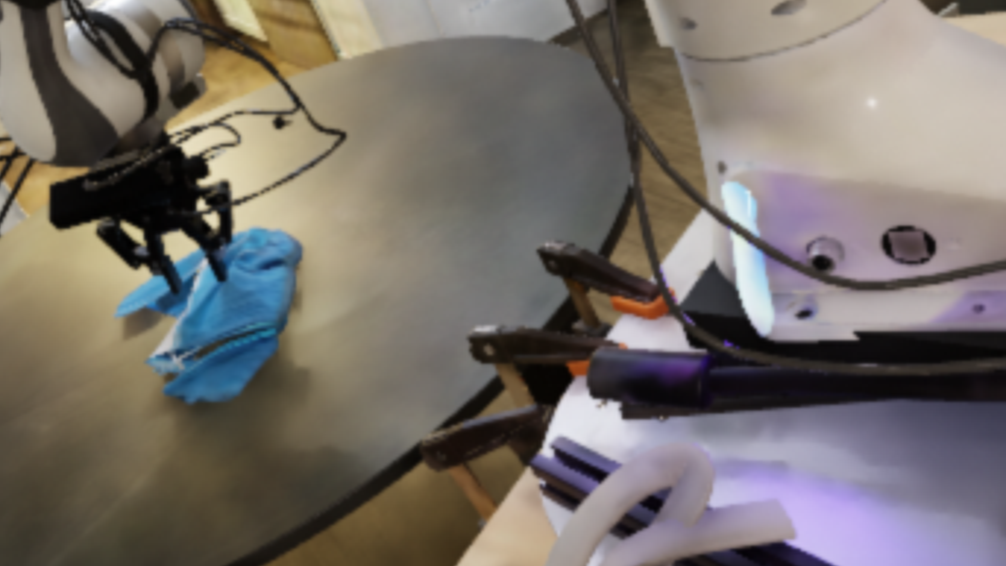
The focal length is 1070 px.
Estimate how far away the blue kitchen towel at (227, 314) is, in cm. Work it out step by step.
Real size ≈ 17.0 cm
Endpoints: (149, 363), (295, 273)
Apparent size = sqrt((295 - 149)^2 + (363 - 273)^2) = 172 px
Depth = focal length * real size / apparent size = 1070 * 17.0 / 172 = 105.8 cm
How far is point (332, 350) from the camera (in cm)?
97.9
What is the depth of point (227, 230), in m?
1.045
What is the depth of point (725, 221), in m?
0.470
